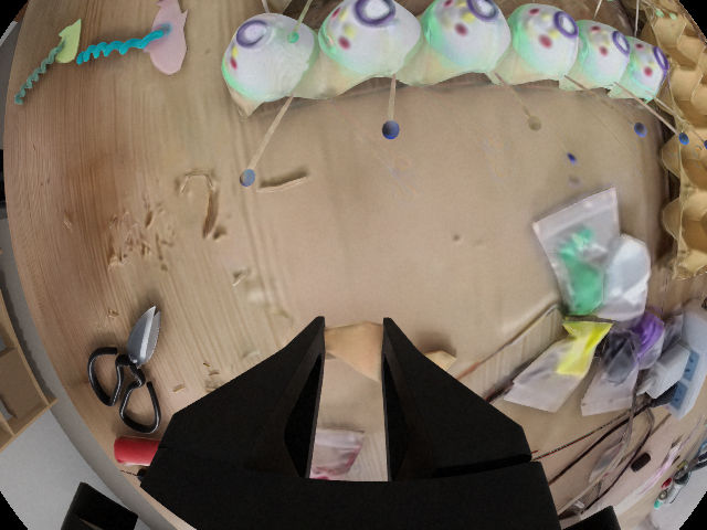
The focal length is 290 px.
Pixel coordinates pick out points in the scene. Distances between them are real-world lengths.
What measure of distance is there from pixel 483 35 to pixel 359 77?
5.9cm

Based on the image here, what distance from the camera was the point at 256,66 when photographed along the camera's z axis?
0.09 metres

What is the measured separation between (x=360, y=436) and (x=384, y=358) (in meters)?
0.10

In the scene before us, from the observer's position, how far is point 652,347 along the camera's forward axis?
140 mm

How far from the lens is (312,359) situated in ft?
0.28

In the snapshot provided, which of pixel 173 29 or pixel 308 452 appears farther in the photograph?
pixel 173 29

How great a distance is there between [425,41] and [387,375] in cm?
14.6

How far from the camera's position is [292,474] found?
0.06m

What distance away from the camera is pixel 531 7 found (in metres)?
0.08

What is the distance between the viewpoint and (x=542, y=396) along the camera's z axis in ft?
0.52

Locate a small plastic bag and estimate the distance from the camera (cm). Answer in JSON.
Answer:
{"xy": [571, 248], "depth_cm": 13.4}

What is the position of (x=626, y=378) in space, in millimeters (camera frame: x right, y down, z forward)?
(217, 90, 144)

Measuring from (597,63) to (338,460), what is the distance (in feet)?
0.98

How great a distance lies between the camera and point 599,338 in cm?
13.8

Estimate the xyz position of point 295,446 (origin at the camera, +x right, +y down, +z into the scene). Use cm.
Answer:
(-2.0, 6.1, 8.3)

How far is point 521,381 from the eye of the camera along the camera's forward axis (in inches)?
6.22

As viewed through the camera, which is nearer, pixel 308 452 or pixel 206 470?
pixel 206 470

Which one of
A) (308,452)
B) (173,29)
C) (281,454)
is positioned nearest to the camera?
(281,454)
